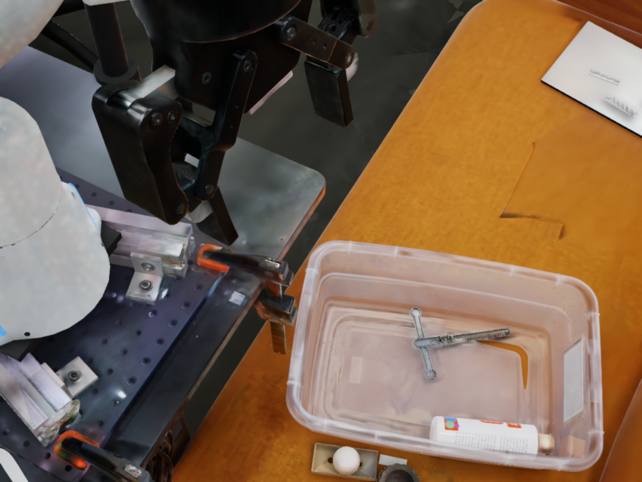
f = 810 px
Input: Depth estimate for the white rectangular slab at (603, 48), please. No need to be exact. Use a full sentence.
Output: The camera is separated from the white rectangular slab at (603, 48) by 5 feet.
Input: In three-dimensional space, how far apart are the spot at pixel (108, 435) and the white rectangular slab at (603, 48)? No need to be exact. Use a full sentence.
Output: The real-world distance between the spot at pixel (108, 435) and the white rectangular slab at (603, 48) is approximately 4 feet.
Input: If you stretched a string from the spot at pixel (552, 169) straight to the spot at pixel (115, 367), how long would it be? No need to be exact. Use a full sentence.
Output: The vector from the spot at pixel (552, 169) to the spot at pixel (115, 367) has a length of 3 feet.
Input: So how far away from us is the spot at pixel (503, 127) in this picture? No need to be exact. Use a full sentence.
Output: The camera depth at the spot at pixel (503, 127) is 5 feet.
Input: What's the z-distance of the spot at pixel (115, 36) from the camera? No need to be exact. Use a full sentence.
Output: The distance between the lens and the spot at pixel (115, 36) is 3 feet.
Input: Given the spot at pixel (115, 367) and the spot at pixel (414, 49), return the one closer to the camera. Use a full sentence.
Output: Between the spot at pixel (115, 367) and the spot at pixel (414, 49), the one closer to the camera is the spot at pixel (115, 367).
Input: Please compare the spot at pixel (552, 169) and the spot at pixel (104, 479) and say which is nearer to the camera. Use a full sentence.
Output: Comparing the spot at pixel (552, 169) with the spot at pixel (104, 479), the nearer to the camera is the spot at pixel (104, 479).
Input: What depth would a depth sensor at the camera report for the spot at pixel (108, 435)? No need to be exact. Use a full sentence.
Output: Along the camera's viewing axis, the spot at pixel (108, 435) is 3 feet out.
